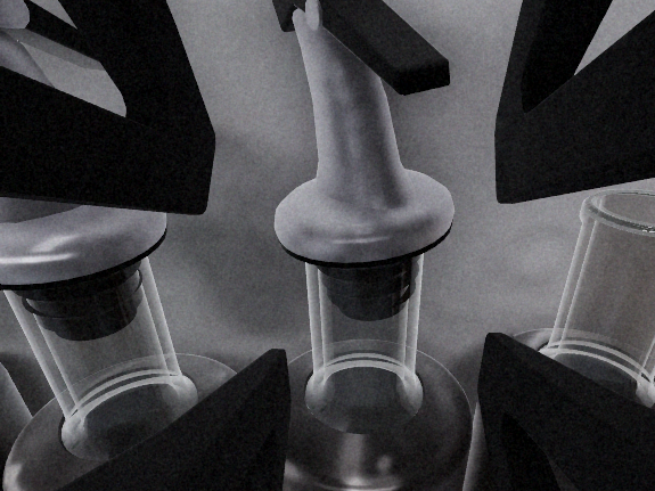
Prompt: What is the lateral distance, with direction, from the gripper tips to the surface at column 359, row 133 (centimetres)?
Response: 0.5 cm left, roughly.

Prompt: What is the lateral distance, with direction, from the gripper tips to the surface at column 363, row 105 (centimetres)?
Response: 0.4 cm left, roughly.

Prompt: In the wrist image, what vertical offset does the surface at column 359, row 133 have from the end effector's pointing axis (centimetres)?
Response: 4.2 cm up.

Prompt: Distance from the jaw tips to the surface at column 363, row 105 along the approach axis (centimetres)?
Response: Looks like 0.7 cm.

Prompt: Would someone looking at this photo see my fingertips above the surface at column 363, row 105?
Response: No.

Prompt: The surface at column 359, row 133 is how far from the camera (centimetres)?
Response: That's 6.9 cm.

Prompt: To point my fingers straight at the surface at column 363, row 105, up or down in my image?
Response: Move up in the image.

